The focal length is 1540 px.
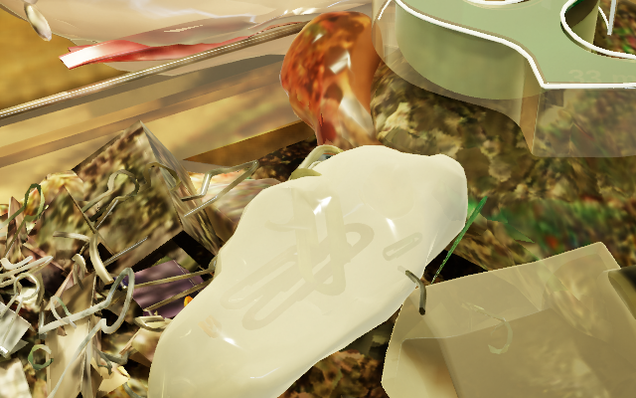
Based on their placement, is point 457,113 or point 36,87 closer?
point 457,113

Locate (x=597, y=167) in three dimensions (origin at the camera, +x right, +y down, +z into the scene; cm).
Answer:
(7.3, -0.8, 40.3)

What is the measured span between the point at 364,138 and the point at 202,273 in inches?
2.31

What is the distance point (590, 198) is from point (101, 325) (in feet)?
0.42

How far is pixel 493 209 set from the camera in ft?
1.30

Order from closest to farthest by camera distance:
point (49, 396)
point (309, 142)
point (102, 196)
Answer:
point (49, 396) → point (102, 196) → point (309, 142)

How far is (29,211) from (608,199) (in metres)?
0.16

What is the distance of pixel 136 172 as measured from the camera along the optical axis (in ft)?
1.39

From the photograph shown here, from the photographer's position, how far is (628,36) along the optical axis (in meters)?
0.43

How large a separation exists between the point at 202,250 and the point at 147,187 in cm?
2.3

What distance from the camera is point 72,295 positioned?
1.289 feet

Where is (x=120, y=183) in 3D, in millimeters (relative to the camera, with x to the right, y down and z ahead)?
(-54, -4, 423)

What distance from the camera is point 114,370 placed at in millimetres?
397

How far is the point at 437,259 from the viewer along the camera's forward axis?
0.43 m

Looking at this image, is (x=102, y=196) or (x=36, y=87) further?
(x=36, y=87)

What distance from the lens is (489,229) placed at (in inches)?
15.69

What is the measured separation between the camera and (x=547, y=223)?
15.32 inches

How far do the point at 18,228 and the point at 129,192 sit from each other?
33 millimetres

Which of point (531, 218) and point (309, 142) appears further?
point (309, 142)

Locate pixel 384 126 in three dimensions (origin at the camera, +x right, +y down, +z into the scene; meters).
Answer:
(0.018, -0.019, 0.410)

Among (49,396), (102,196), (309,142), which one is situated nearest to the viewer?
(49,396)

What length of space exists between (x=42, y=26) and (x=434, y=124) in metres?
0.11

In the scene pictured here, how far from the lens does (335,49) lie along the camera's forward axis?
1.396 feet
